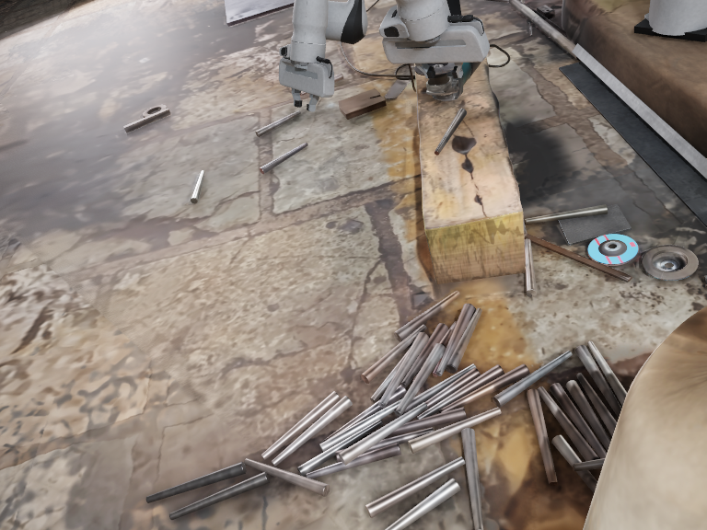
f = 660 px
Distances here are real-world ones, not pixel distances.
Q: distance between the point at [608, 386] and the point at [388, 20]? A straight line from the point at [608, 386] to the point at [388, 20] would be 75cm long.
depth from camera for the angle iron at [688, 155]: By my estimate, the angle iron at [688, 155] is 133cm from the camera.
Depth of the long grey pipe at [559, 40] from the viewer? The long grey pipe at [559, 40] is at a depth of 189cm.
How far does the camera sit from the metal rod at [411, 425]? The range from the camera to the metal rod at [411, 425] is 99cm.
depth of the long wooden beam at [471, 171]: Looking through the camera, the long wooden beam at [471, 171] is about 127cm away.
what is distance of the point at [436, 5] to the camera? The depth of the point at [436, 5] is 115cm.
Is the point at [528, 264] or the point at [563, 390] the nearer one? Between the point at [528, 264] and the point at [563, 390], the one closer to the camera is the point at [563, 390].
